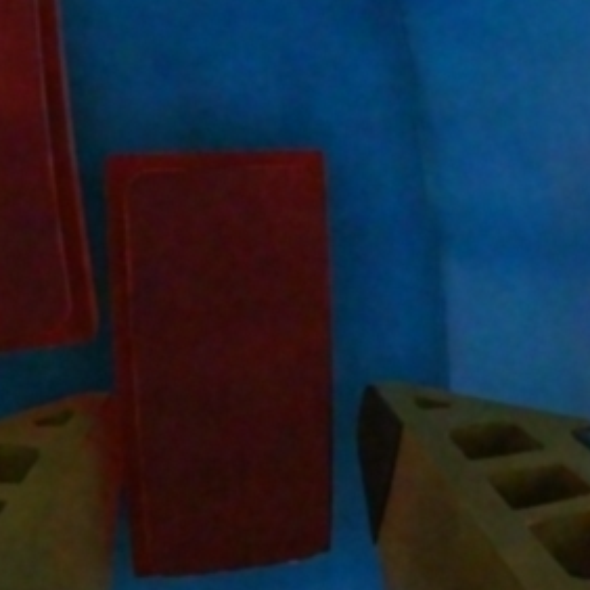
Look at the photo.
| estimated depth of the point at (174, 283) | 0.076 m |
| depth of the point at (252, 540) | 0.083 m |
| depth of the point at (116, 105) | 0.094 m |
